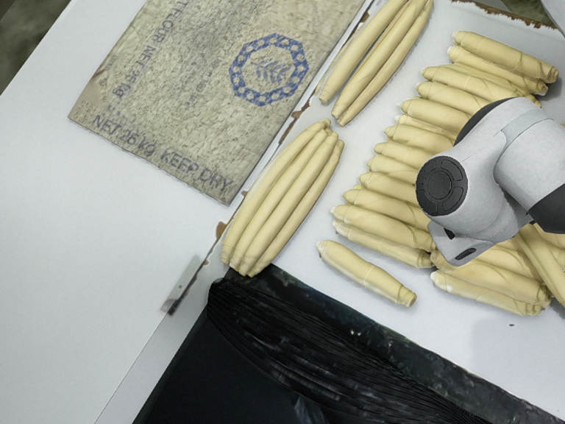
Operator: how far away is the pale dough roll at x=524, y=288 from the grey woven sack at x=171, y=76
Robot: 2.7ft
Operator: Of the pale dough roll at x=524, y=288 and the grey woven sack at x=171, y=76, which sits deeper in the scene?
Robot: the grey woven sack
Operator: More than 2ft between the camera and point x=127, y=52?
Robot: yes
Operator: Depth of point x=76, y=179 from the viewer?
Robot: 4.7ft
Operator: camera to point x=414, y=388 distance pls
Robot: 3.5ft
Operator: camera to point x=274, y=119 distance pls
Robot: 4.5ft
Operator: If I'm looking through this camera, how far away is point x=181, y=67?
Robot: 4.8ft
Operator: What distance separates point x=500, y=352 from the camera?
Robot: 3.6ft
